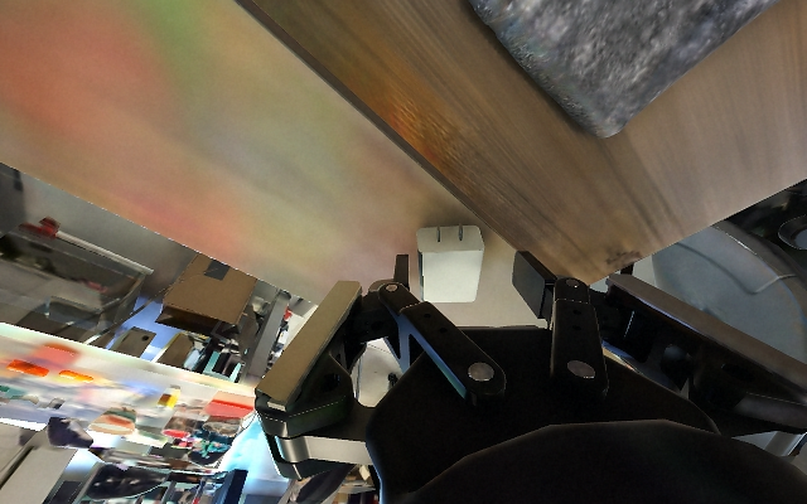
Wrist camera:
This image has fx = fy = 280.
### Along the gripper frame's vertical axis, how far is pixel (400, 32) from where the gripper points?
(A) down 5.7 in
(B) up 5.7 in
(B) up 5.7 in

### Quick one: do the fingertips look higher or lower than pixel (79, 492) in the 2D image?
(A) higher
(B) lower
(A) higher

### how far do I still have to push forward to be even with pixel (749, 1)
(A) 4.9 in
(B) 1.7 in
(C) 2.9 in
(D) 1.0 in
(C) 2.9 in

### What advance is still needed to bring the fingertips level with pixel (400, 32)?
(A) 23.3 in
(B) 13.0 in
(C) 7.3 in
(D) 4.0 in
(D) 4.0 in

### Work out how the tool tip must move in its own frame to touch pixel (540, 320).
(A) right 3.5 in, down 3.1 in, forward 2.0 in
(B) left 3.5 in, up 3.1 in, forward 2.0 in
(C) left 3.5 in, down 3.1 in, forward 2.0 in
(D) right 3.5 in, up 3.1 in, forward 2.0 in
(A) right 3.5 in, down 3.1 in, forward 2.0 in

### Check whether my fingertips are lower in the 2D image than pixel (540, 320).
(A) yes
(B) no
(B) no

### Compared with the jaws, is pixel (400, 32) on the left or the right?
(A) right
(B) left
(B) left

